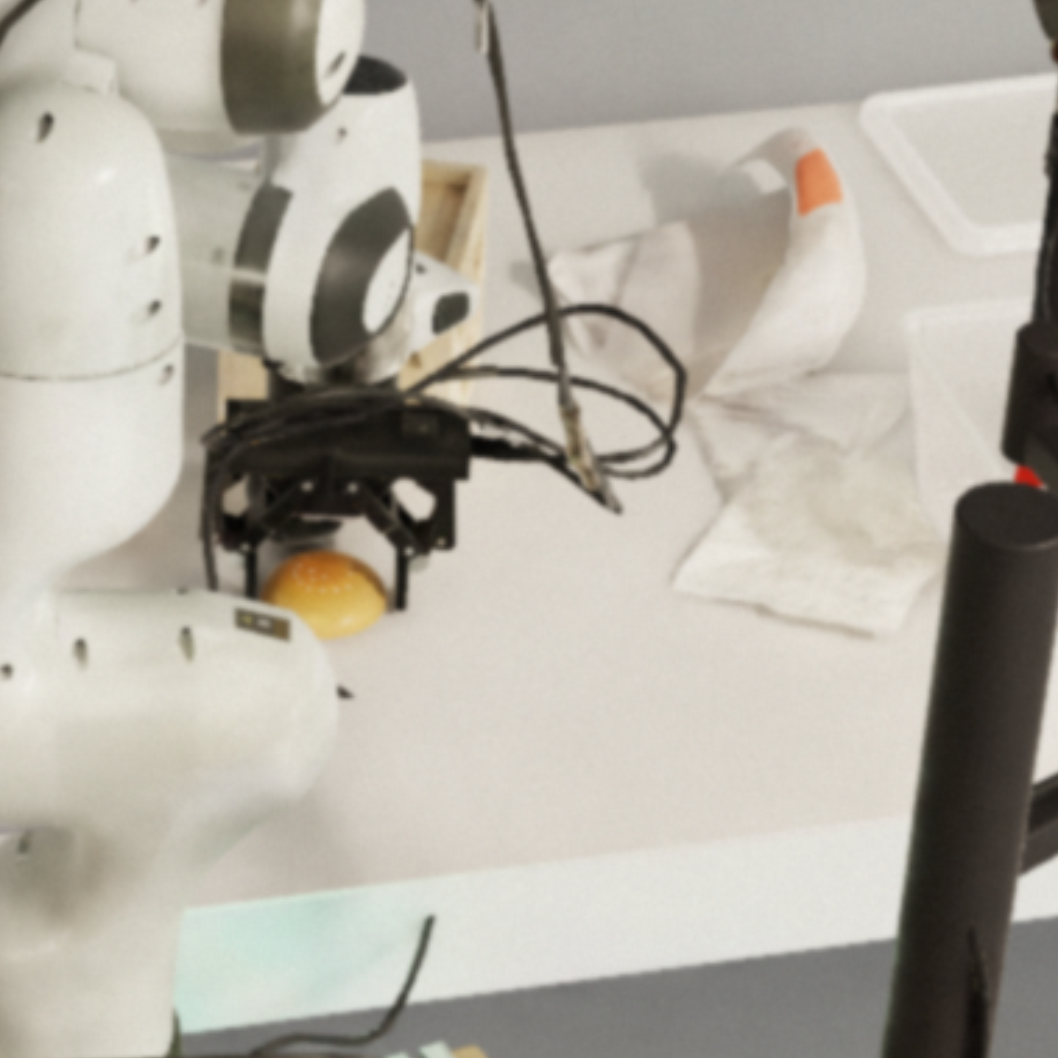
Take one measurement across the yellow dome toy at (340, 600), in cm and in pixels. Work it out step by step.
Real size ≈ 6.7 cm
Opposite edges: (282, 562), (374, 622)
Size in the image = √((374 − 282)² + (622 − 562)²) = 110 px
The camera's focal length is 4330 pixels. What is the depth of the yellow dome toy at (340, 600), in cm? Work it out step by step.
Depth = focal length × real size ÷ size in the image = 4330 × 6.7 ÷ 110 = 263.7 cm
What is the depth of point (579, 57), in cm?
292.6
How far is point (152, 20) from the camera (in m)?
1.84
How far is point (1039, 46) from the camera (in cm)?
300.5
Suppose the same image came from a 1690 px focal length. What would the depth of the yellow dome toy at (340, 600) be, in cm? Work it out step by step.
Depth = focal length × real size ÷ size in the image = 1690 × 6.7 ÷ 110 = 102.9 cm
